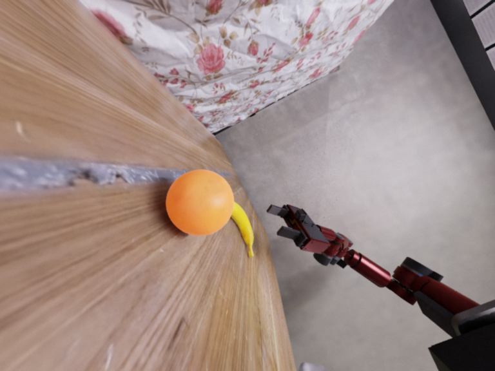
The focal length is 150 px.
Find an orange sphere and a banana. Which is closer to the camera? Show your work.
Orange sphere: at (199, 199), depth ≈ 13.9 cm
Banana: at (239, 219), depth ≈ 38.8 cm
Compare the depths: 13.9 < 38.8
Closer to the camera: orange sphere
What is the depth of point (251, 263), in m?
0.373
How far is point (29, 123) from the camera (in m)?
0.089
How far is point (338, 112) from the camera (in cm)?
96.4
